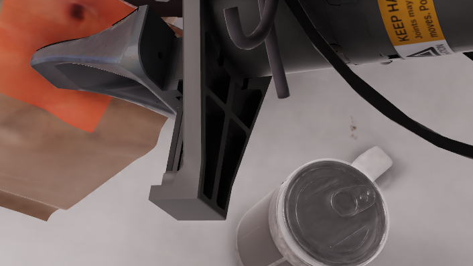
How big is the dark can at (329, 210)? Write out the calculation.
Physical size ≈ 7.5 cm
Opposite edges: (300, 166), (365, 264)
Size in pixels = √((365 - 300)² + (264 - 166)²) = 118 px
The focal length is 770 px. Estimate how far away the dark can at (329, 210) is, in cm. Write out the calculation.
Distance from the camera = focal length · physical size / size in pixels = 770 · 7.5 / 118 = 48.9 cm
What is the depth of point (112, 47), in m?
0.278
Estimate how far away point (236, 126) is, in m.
0.271
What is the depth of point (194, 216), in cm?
25.7
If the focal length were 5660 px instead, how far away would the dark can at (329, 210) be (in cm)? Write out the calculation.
Distance from the camera = focal length · physical size / size in pixels = 5660 · 7.5 / 118 = 359.7 cm
